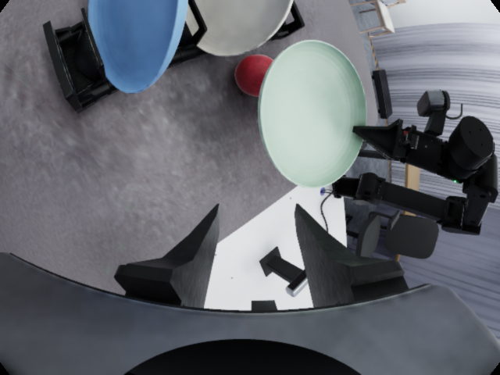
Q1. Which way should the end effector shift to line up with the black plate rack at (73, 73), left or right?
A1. Left for the black plate rack at (73, 73).

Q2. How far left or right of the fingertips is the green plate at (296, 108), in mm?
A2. It's 55 mm to the right.

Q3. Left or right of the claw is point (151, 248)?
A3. Pretty sure it's left.

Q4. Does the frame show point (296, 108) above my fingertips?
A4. Yes.

